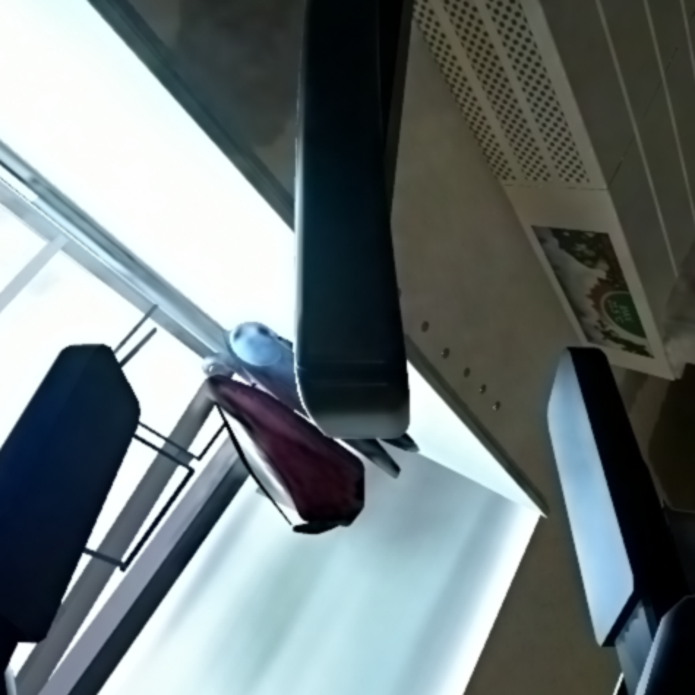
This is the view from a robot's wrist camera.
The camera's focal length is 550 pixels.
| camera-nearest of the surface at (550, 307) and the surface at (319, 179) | the surface at (319, 179) |
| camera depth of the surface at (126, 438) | 11.2 cm |
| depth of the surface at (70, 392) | 9.4 cm |
